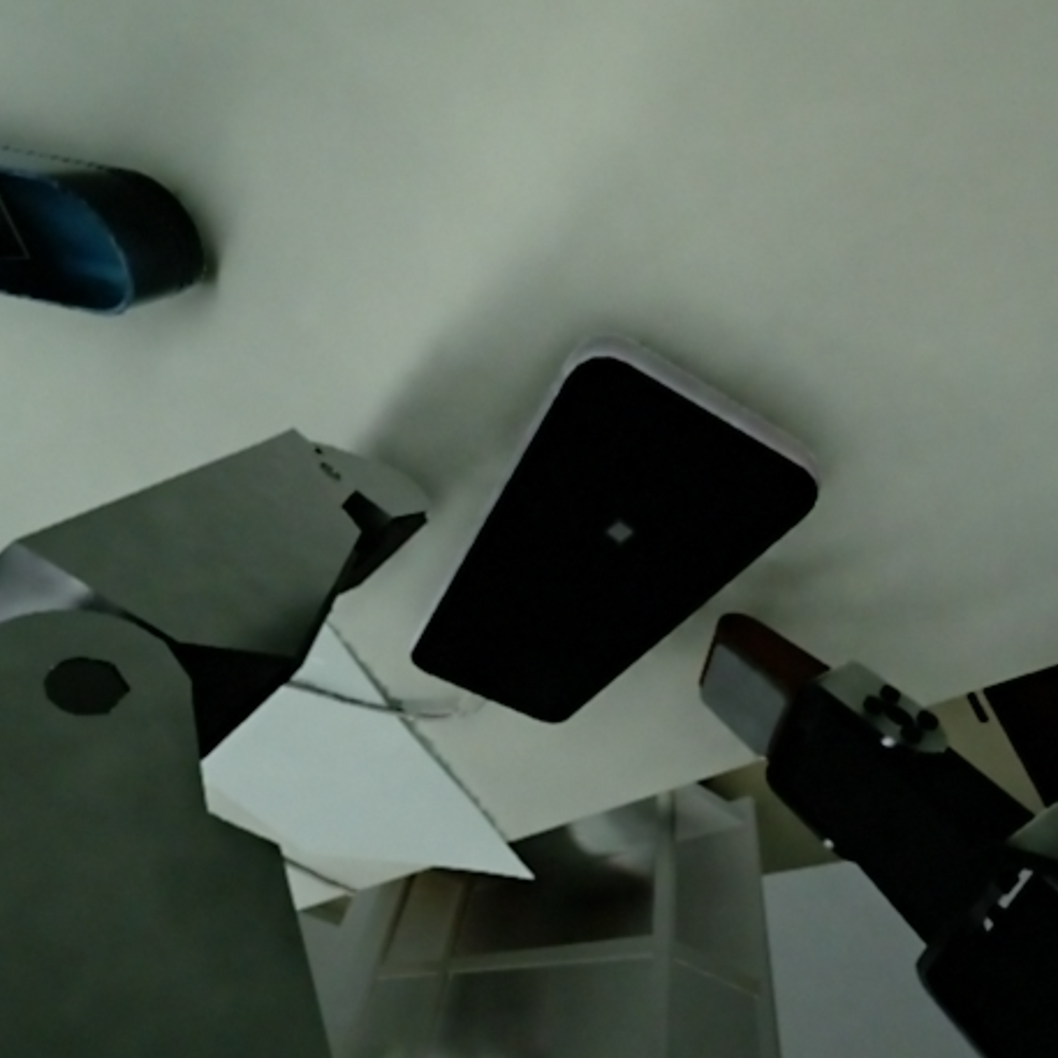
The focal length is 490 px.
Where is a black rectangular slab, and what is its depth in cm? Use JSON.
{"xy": [616, 482], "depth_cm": 12.3}
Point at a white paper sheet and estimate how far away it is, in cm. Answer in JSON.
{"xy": [359, 758], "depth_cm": 28.3}
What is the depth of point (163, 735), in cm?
3.7
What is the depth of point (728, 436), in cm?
11.1
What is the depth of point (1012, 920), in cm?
8.7
